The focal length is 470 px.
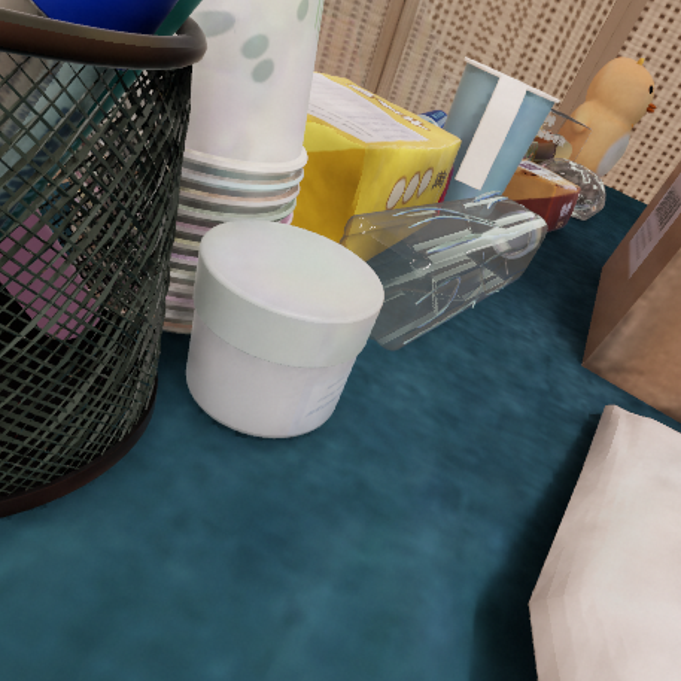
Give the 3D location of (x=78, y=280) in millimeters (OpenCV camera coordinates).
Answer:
(-73, -16, 139)

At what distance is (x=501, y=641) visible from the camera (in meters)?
0.112

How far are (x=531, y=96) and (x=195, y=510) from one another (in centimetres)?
36.2

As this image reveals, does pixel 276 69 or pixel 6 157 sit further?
pixel 276 69

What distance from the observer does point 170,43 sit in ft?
0.250

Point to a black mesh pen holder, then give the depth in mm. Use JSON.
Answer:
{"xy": [67, 407], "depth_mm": 98}

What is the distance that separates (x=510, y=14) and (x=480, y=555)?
4.151 feet

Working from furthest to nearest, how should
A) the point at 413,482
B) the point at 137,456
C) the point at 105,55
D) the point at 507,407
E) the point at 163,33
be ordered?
1. the point at 507,407
2. the point at 413,482
3. the point at 137,456
4. the point at 163,33
5. the point at 105,55

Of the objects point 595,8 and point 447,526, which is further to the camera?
point 595,8

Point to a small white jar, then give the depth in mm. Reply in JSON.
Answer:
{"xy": [292, 410], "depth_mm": 136}

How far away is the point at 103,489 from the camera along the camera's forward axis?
115 mm

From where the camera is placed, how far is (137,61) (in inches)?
2.78

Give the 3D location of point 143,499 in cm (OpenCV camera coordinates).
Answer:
(-4.8, 4.0, 11.6)

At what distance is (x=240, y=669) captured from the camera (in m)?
0.092

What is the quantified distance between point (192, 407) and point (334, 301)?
0.057 m

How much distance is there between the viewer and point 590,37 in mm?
1128

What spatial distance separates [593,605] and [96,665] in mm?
103

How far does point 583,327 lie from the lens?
30.1 centimetres

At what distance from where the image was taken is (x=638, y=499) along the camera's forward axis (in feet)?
0.437

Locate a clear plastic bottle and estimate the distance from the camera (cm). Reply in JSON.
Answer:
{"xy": [449, 246], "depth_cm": 19.4}
